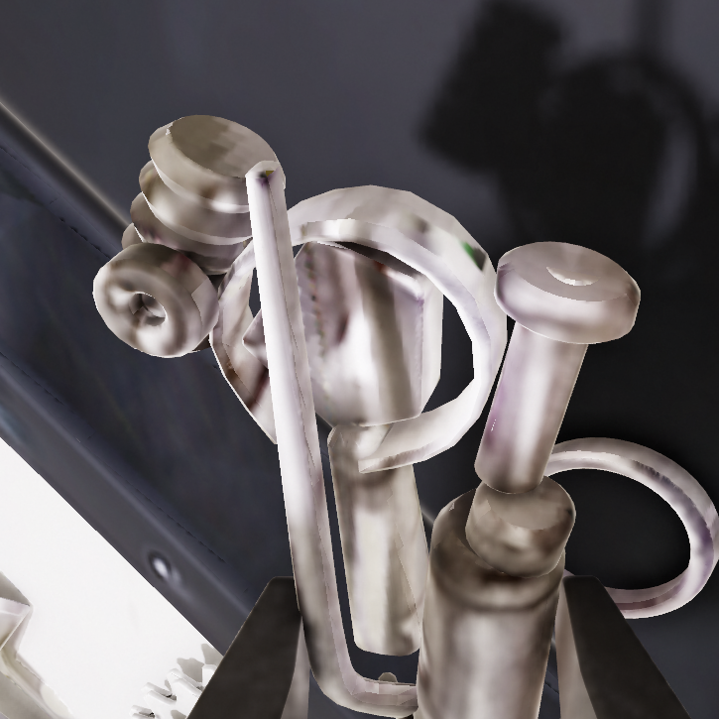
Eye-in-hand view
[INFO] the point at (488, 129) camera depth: 6.0 inches
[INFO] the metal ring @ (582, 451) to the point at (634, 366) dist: 0.7 inches
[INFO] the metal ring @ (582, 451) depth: 6.6 inches
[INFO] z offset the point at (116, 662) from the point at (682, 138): 6.2 inches
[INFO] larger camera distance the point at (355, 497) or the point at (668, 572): the point at (668, 572)
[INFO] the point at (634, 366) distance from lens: 6.3 inches
